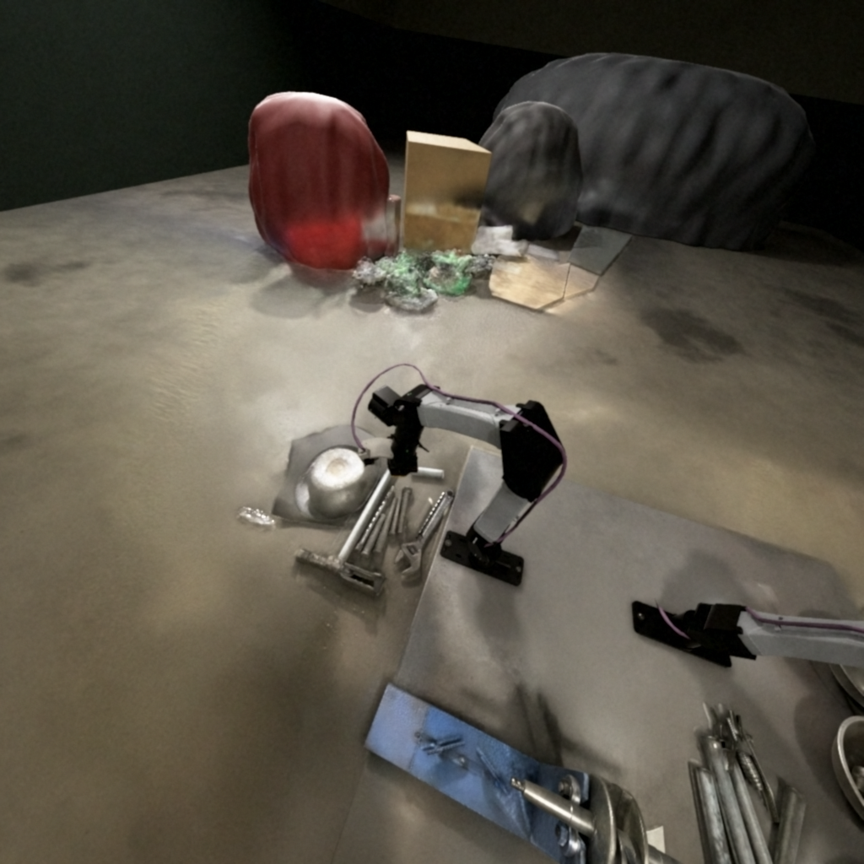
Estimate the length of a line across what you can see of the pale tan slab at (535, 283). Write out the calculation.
Physical span ≈ 43.1 cm
Edge pixels: (491, 274), (564, 290)
Span in the image = √((564 - 491)² + (290 - 274)²) = 75 px
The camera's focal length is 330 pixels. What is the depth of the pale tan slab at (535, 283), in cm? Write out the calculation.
Distance from the camera = focal length × physical span / span in the image = 330 × 43.1 / 75 = 189.6 cm
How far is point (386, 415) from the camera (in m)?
0.685
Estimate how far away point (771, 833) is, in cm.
54.7
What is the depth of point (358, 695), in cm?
60.2
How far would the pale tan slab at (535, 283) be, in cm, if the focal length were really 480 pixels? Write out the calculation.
Distance from the camera = focal length × physical span / span in the image = 480 × 43.1 / 75 = 275.8 cm
